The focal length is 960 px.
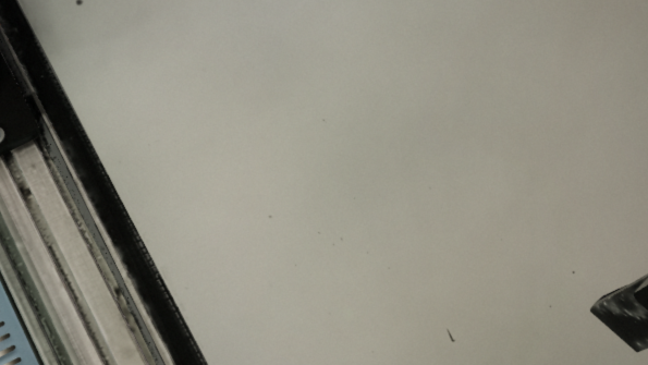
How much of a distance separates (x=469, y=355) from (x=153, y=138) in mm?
317

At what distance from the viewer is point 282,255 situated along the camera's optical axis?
2.537 ft

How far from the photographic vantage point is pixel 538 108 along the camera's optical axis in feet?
2.737

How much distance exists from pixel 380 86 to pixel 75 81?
264 mm

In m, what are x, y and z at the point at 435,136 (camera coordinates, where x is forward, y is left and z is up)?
(0.820, -0.095, 0.039)

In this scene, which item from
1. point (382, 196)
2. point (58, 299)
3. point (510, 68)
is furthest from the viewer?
point (510, 68)

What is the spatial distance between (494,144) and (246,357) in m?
0.278

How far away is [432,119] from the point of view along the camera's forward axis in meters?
0.826

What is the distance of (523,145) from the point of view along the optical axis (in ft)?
2.690

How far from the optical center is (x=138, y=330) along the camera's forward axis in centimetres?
74.9

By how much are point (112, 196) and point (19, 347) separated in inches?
5.56

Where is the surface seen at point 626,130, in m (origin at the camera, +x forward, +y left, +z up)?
(0.830, -0.261, 0.045)

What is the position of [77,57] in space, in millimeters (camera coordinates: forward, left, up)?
(834, 215, 109)

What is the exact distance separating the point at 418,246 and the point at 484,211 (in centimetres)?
6.4

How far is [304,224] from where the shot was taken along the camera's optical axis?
2.572 ft

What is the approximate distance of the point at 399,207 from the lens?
0.794 m

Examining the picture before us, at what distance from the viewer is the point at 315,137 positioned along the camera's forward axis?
32.06 inches

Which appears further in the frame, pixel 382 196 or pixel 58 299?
pixel 382 196

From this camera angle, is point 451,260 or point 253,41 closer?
point 451,260

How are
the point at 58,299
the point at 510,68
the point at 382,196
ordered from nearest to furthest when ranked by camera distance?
the point at 58,299
the point at 382,196
the point at 510,68

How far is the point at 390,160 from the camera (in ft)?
2.655

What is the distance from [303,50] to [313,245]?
0.595 feet

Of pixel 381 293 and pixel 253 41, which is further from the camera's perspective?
pixel 253 41
